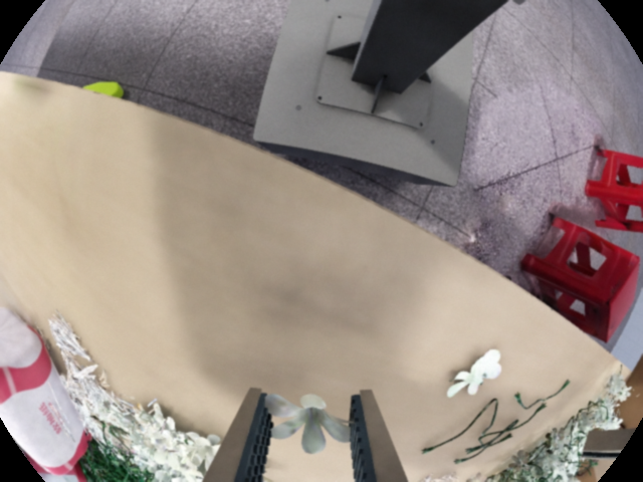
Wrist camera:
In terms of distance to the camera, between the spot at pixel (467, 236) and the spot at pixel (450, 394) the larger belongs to the spot at pixel (467, 236).
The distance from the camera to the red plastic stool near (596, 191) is 76.4 cm.
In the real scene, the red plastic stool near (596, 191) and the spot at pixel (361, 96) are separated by 143.6 cm, point to point.
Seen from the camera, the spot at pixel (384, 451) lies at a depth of 4.8 cm.
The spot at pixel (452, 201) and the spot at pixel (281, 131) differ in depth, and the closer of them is the spot at pixel (281, 131).
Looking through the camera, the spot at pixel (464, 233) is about 88.5 cm away.
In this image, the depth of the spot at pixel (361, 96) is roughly 48.6 cm.
